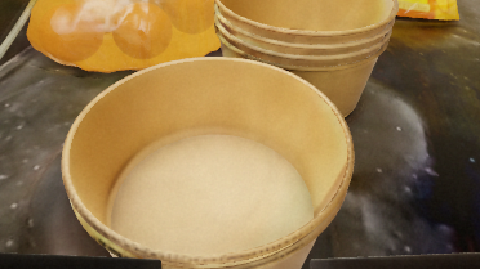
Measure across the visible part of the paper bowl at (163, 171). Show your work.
Actual size ≈ 13.6 cm
Opposite edges: (62, 162), (353, 162)
Apparent size = 353 - 62 = 291 px
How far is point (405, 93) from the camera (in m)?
0.334
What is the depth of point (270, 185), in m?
0.232
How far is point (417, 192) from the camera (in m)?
0.243
